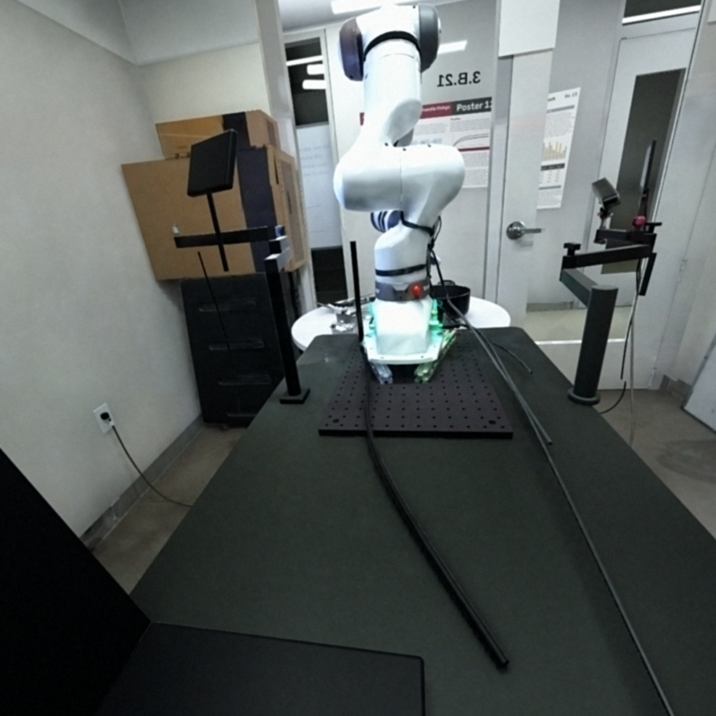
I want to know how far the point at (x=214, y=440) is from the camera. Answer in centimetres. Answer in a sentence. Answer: By my estimate, the point at (x=214, y=440) is 197.9 cm from the camera.
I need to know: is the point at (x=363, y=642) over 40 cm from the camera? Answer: No
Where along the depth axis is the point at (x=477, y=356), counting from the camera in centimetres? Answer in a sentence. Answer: The distance from the camera to the point at (x=477, y=356) is 76.5 cm.
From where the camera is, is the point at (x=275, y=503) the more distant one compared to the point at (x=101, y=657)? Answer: Yes
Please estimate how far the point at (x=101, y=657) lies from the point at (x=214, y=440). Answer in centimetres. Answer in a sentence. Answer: The 3D distance between the point at (x=101, y=657) and the point at (x=214, y=440) comes to 185.3 cm.
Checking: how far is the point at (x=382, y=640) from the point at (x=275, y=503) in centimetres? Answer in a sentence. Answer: A straight line from the point at (x=382, y=640) to the point at (x=275, y=503) would be 20.4 cm long.
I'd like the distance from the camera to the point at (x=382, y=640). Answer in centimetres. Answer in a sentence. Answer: From the lens, the point at (x=382, y=640) is about 29.4 cm away.
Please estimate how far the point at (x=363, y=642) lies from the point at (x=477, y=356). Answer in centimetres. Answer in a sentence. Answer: The Euclidean distance from the point at (x=363, y=642) to the point at (x=477, y=356) measures 59.6 cm.
